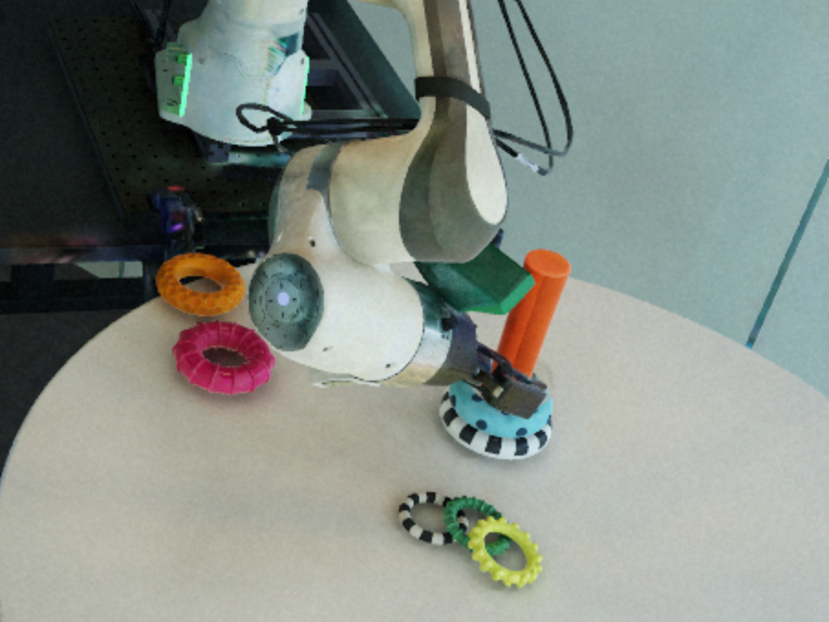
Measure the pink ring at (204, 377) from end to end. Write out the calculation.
True size ≈ 9.7 cm
Edge pixels: (172, 348), (274, 366)
Apparent size = √((274 − 172)² + (366 − 348)²) = 104 px
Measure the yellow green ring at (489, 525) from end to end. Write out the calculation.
True size ≈ 6.5 cm
Edge pixels: (474, 526), (535, 576)
Apparent size = √((535 − 474)² + (576 − 526)²) = 79 px
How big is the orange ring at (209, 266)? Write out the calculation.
True size ≈ 8.6 cm
Edge pixels: (157, 276), (243, 293)
Apparent size = √((243 − 157)² + (293 − 276)²) = 88 px
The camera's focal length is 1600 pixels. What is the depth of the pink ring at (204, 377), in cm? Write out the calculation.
Distance from the camera = focal length × true size / apparent size = 1600 × 9.7 / 104 = 149.2 cm
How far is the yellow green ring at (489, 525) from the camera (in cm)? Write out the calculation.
Distance from the camera = focal length × true size / apparent size = 1600 × 6.5 / 79 = 131.6 cm
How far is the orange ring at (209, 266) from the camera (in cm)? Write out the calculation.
Distance from the camera = focal length × true size / apparent size = 1600 × 8.6 / 88 = 156.4 cm
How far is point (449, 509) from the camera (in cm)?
137.3
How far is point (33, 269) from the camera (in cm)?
297.9
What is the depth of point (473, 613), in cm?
130.8
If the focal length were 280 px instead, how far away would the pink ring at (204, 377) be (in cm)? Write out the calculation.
Distance from the camera = focal length × true size / apparent size = 280 × 9.7 / 104 = 26.1 cm
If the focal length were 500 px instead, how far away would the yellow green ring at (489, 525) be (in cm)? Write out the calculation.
Distance from the camera = focal length × true size / apparent size = 500 × 6.5 / 79 = 41.1 cm
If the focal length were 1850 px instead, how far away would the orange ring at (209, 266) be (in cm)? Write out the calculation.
Distance from the camera = focal length × true size / apparent size = 1850 × 8.6 / 88 = 180.8 cm
